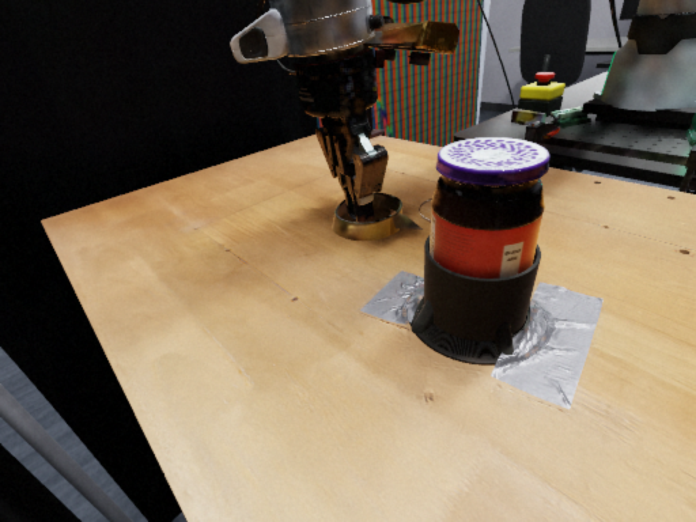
The range from the camera to the black jar holder at pixel (461, 301) is 25.7 cm.
The distance between the lens and the spot at (600, 420) is 22.4 cm.
Seen from the camera, the dark jar at pixel (491, 226) lies at a depth of 22.4 cm.
